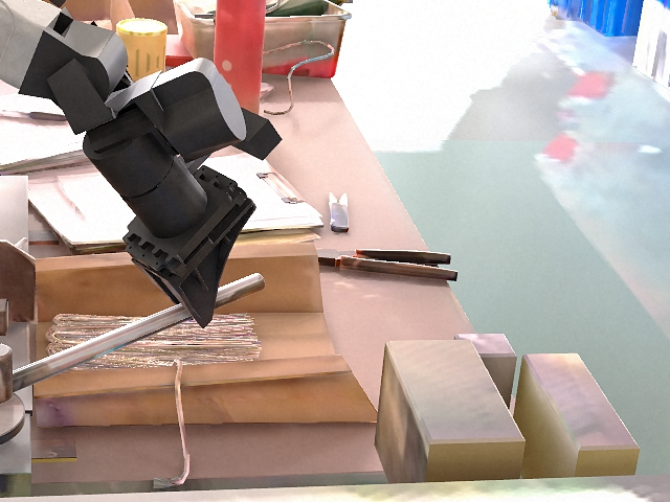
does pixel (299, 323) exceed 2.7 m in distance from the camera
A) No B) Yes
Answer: A) No
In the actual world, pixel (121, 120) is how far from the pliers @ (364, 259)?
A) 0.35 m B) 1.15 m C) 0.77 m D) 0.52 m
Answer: D) 0.52 m
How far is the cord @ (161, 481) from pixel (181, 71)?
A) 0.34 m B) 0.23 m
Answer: A) 0.34 m
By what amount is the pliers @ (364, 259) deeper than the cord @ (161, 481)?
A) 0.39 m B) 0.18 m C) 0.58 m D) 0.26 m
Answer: A) 0.39 m
